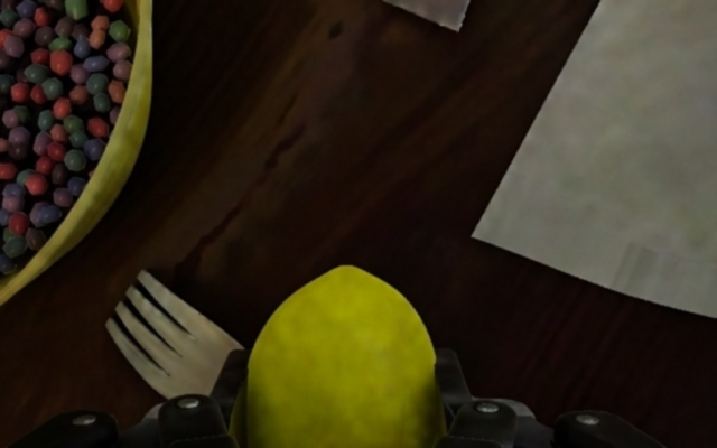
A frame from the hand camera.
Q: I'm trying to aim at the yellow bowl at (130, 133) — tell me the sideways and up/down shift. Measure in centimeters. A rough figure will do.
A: left 5 cm, up 6 cm
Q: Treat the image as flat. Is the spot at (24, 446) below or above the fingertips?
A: below
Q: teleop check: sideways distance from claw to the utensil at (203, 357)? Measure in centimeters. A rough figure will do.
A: left 4 cm
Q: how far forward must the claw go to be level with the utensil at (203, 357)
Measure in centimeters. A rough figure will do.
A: about 2 cm
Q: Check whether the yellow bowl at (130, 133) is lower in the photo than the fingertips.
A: no
